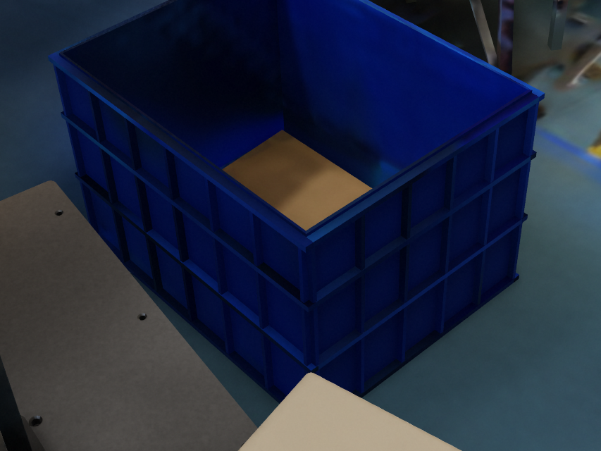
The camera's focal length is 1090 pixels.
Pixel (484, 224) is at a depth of 1.52 meters.
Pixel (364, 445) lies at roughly 0.85 meters from the camera.
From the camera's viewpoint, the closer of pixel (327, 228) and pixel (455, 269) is pixel (327, 228).
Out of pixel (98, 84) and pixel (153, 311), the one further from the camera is pixel (98, 84).
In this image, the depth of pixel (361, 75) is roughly 1.71 meters.
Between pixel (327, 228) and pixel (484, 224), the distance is 0.34 meters.
